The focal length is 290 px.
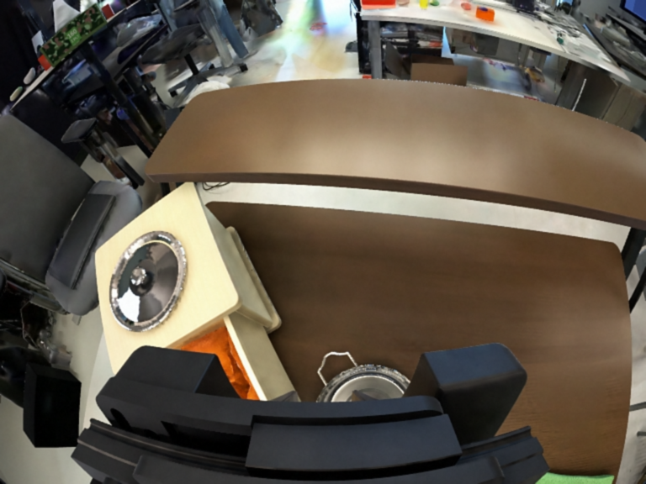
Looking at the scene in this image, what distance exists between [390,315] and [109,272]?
299mm

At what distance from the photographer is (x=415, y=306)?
0.944ft

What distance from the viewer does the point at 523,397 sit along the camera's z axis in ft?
0.717

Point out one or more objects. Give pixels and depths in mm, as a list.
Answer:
- laptop (68, 260): 724 mm
- wooden box (232, 290): 208 mm
- silver pot lid (137, 272): 215 mm
- office chair (179, 47): 1305 mm

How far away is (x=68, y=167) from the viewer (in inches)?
30.84

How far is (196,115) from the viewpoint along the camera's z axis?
0.994 ft

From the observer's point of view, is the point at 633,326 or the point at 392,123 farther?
the point at 633,326

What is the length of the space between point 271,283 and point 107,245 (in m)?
0.197

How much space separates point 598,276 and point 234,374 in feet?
1.459

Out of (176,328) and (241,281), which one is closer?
(176,328)

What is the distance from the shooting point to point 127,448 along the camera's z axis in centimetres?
3.1

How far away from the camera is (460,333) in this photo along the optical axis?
0.872ft

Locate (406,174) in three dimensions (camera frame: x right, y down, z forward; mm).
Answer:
(64, -52, 209)

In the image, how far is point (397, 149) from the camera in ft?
0.729

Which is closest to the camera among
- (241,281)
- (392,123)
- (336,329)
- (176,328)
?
(176,328)

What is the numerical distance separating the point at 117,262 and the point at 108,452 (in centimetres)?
27.0

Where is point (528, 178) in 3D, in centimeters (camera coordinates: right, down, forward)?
(16.9, -5.2, 19.0)

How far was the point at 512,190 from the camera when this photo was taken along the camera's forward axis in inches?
7.39
